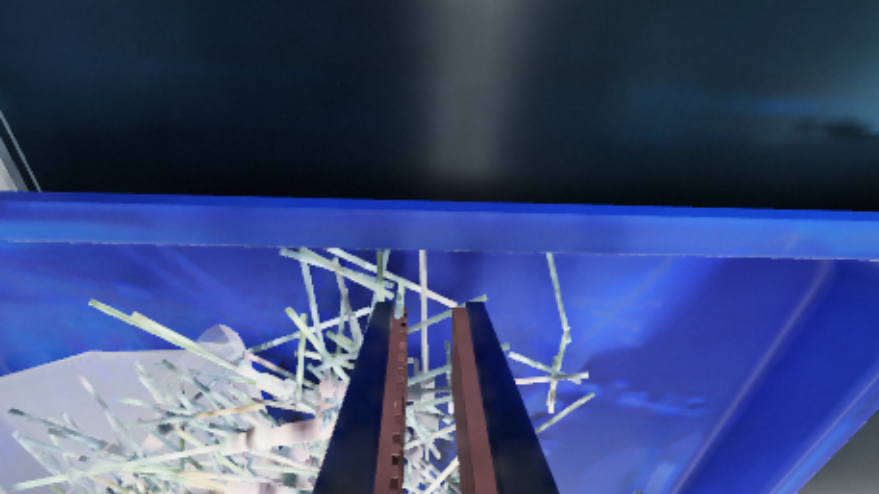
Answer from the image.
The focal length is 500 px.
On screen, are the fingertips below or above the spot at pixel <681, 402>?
Above

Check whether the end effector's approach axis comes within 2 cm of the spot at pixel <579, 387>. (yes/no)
No

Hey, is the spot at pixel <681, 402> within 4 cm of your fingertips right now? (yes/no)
No

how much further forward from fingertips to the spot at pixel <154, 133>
2 cm

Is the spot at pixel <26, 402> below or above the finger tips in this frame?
Below

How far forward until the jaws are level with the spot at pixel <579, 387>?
3 cm

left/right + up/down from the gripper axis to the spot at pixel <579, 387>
Right 5 cm and down 4 cm

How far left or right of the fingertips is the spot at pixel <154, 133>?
Left 6 cm

